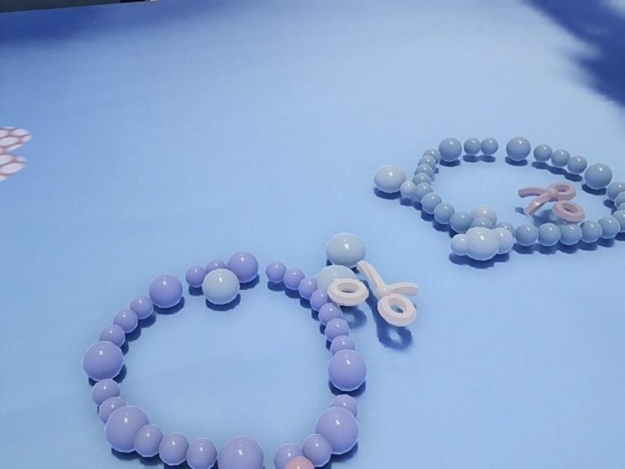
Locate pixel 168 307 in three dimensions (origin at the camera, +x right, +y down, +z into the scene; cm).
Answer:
(-3.3, 1.7, 12.9)

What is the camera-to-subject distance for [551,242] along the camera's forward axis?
0.143 m

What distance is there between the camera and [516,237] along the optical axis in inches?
5.72

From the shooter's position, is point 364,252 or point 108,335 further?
point 364,252

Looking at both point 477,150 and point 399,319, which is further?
point 477,150

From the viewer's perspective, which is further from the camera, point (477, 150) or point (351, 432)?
point (477, 150)

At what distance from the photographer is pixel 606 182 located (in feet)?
0.547

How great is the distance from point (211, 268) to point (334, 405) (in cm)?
4.8

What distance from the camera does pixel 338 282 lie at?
12.3 cm

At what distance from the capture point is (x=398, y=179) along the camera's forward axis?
0.542 feet

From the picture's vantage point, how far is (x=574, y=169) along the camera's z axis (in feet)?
0.570

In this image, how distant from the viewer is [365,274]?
0.422 feet

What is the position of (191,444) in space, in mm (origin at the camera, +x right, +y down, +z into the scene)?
(-20, 36, 95)

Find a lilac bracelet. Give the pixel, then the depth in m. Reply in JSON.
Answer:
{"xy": [134, 436], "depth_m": 0.097}

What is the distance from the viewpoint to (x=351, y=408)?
0.330 ft

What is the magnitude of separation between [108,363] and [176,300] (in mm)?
23

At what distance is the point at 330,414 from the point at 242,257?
48mm

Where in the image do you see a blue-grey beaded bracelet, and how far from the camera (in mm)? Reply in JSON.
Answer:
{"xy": [570, 212], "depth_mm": 149}

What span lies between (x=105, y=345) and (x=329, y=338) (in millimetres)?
45
